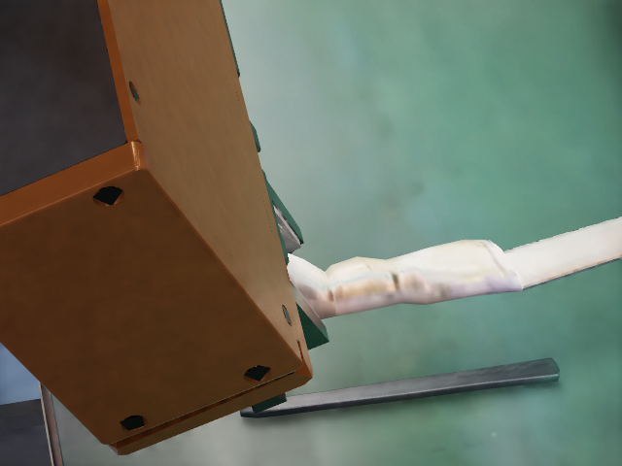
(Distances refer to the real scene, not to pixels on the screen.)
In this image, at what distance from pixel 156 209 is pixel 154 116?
20 mm

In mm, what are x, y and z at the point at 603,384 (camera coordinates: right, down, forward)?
(74, 38, 622)

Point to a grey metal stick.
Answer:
(390, 389)

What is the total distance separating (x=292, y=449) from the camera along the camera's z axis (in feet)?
1.991

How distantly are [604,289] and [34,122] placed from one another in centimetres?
25.4

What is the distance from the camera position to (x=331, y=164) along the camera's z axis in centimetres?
69.1

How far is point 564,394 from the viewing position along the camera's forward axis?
24.40 inches

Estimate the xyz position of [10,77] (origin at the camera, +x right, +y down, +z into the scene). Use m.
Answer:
(-0.053, -0.028, 0.439)

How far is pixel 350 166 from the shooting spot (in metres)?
0.690

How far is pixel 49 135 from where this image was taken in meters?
0.429

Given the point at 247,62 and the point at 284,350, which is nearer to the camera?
the point at 284,350

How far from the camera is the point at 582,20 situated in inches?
29.17

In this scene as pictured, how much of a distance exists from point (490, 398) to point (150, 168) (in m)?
0.217

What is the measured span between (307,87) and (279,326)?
255 mm

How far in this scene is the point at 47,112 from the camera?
0.432 meters

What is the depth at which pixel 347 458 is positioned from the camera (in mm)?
604

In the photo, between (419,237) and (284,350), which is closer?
(284,350)

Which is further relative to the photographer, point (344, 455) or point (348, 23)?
point (348, 23)
